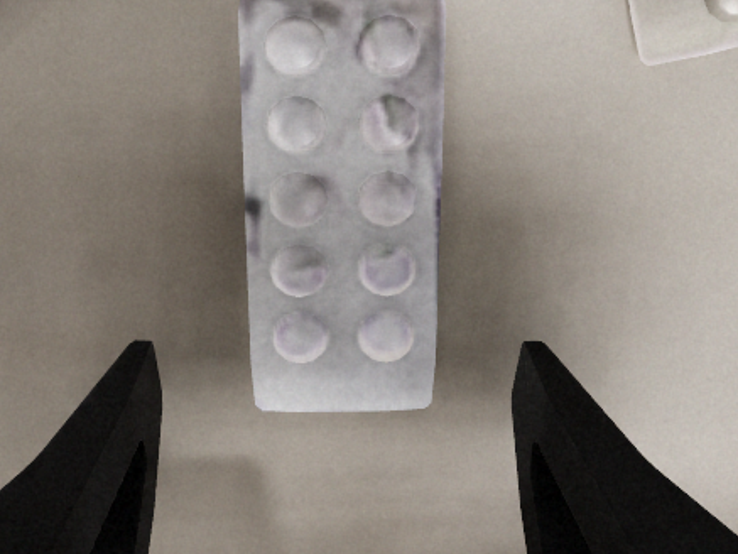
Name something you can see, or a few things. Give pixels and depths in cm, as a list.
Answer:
- loose blister pack [309,162]: 16.6 cm

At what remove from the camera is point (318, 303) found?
0.573 feet

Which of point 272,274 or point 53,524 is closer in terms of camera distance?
point 53,524

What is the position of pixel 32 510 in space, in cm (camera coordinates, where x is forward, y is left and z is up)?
(9.8, 3.6, -2.5)

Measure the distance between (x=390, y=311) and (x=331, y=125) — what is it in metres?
0.036

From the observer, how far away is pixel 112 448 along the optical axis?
0.375 feet

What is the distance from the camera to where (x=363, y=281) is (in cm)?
17.1

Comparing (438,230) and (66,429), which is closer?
(66,429)

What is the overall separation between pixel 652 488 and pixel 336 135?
0.279 feet

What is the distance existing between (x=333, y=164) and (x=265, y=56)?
0.072 feet

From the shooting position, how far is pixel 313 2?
15.8 cm

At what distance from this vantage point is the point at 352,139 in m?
0.165

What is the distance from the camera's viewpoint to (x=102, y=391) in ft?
0.402

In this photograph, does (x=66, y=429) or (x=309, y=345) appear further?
(x=309, y=345)

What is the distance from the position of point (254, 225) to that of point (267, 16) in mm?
37

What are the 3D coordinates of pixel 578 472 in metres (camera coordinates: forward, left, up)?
(0.113, -0.025, -0.023)

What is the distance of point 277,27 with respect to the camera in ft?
0.514

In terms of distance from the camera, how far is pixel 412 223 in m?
0.170
